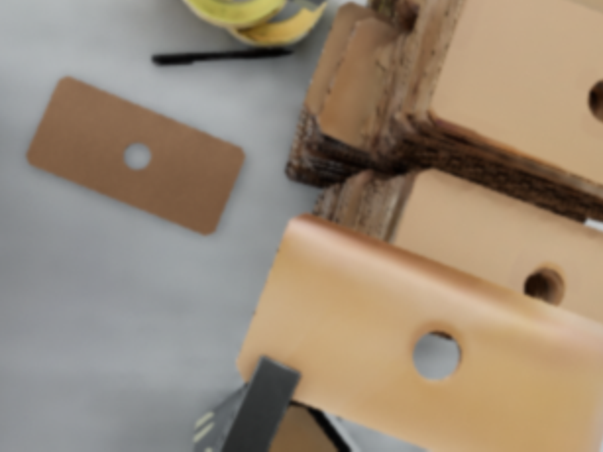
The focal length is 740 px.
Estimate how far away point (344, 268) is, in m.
0.385
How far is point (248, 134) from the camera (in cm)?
72.7
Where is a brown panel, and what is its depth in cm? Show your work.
Pixel: (67, 134)
Edges: (43, 117), (229, 194)
Apparent span = sqrt((229 - 43)^2 + (194 - 117)^2) = 201 px
Physical span: about 19.1 cm
Depth = focal length * physical span / apparent span = 740 * 19.1 / 201 = 70.3 cm
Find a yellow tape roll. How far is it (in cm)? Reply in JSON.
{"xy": [240, 8], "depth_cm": 68.4}
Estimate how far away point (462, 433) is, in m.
0.382
